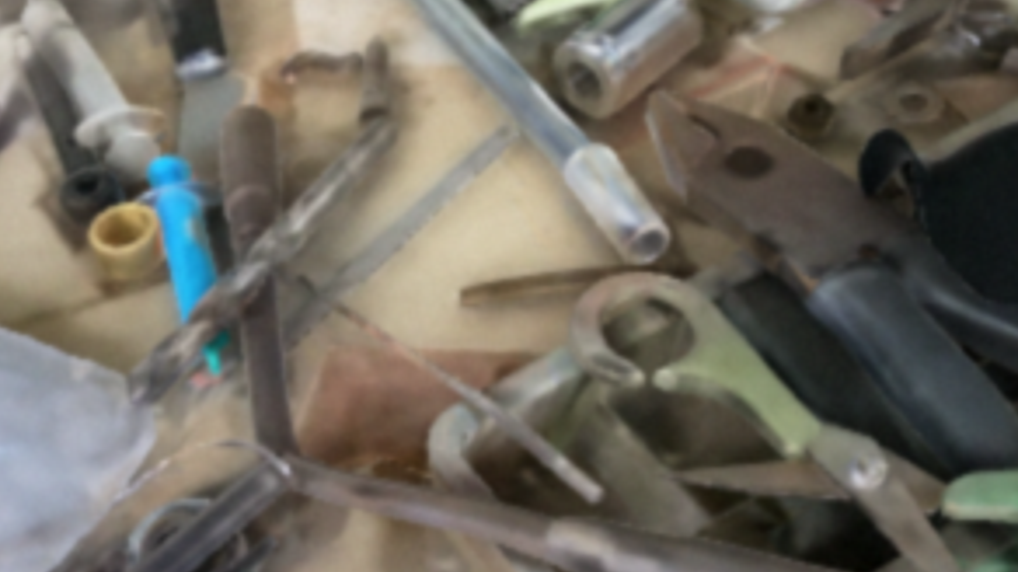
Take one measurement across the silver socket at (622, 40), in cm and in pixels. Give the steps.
Real size ≈ 2.4 cm
Edge pixels: (601, 14), (655, 78)
Size in the image = √((655 - 601)² + (78 - 14)²) = 84 px
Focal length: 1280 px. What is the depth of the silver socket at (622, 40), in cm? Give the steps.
Depth = focal length × real size / size in the image = 1280 × 2.4 / 84 = 36.6 cm
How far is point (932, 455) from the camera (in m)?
0.260
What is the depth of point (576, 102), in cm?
38.2
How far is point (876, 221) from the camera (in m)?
0.292
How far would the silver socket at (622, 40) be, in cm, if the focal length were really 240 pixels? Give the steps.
Depth = focal length × real size / size in the image = 240 × 2.4 / 84 = 6.9 cm
